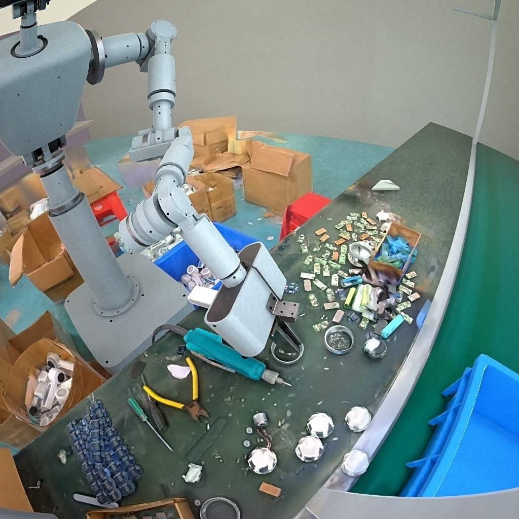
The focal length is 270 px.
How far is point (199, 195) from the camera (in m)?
1.790
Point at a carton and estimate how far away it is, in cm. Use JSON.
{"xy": [284, 173], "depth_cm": 184.6}
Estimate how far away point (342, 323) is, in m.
0.515
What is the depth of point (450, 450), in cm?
21.7
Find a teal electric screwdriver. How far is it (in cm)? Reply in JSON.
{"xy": [206, 347], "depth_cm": 45.7}
